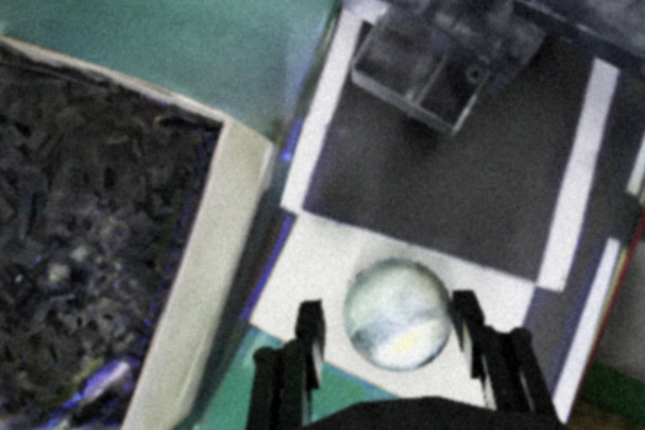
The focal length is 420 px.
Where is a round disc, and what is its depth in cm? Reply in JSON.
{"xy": [412, 333], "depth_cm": 19.7}
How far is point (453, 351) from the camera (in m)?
0.214
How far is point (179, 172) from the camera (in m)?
0.178
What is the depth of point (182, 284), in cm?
16.4
